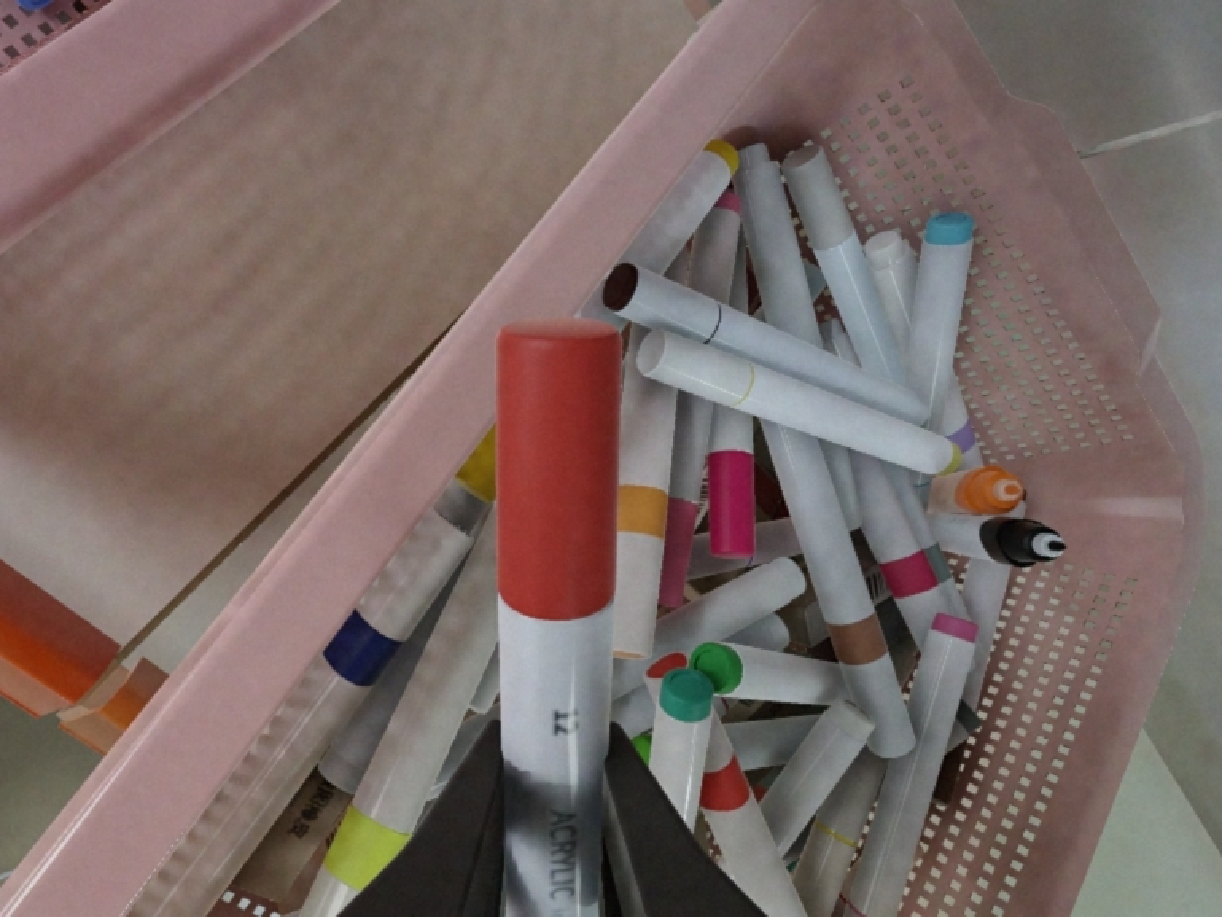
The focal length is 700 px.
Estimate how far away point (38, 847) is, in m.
0.102
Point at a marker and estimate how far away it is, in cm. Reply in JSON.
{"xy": [823, 554], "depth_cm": 21.7}
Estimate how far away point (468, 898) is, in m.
0.062
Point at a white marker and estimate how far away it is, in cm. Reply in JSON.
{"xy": [548, 632], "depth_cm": 7.7}
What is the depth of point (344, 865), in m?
0.149
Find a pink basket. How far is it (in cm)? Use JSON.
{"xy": [131, 822], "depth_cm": 10.5}
